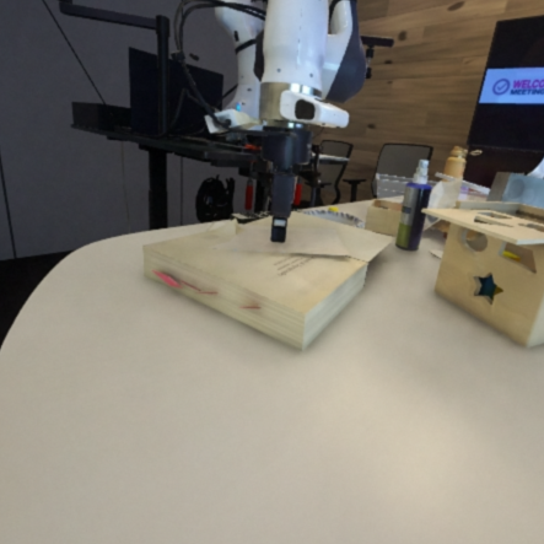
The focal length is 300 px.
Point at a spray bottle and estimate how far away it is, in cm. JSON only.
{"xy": [410, 233], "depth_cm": 62.4}
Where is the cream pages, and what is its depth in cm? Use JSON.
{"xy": [311, 246], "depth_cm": 45.9}
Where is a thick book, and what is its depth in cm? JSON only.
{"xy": [295, 283], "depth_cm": 33.7}
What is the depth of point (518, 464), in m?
0.210
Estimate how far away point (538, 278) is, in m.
0.333
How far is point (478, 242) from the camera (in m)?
0.459
